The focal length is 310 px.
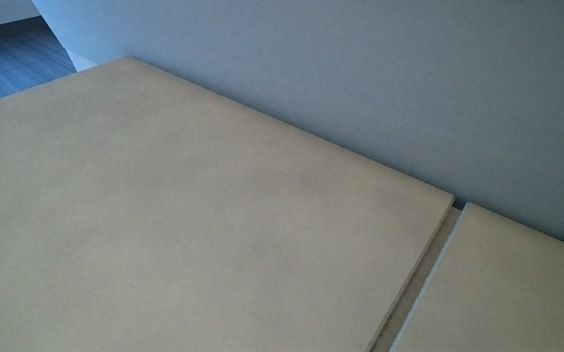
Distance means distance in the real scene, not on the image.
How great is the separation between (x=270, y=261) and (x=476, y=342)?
61 millimetres

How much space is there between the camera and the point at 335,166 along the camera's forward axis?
13.5 centimetres

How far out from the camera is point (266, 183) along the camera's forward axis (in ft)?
0.420

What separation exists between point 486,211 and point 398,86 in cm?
5.7

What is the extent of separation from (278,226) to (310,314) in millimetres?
33

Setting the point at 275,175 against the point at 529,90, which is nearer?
the point at 529,90

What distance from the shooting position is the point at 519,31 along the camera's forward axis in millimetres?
75

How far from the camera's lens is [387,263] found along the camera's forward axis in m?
0.099

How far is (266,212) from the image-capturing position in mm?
117

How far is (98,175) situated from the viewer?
13.5 centimetres

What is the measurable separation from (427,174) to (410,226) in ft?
0.088

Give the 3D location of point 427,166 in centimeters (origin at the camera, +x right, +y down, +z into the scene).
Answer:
(5.7, -0.4, 12.1)

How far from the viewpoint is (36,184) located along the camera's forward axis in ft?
0.432

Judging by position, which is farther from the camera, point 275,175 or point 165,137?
point 165,137

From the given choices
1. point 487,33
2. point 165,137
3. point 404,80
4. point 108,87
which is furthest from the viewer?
point 108,87

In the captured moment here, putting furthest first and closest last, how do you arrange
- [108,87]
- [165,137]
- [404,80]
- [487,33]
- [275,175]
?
[108,87] > [165,137] > [275,175] > [404,80] > [487,33]

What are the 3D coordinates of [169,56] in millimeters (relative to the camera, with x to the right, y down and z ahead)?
(-73, -78, 199)

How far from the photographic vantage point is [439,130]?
0.352 ft

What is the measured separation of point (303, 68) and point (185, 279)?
0.094 m

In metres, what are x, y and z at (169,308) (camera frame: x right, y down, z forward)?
(-0.033, 0.039, 0.090)

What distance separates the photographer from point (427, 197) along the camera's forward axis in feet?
0.393

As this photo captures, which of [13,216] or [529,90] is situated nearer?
[529,90]

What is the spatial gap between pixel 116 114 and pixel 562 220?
205 mm
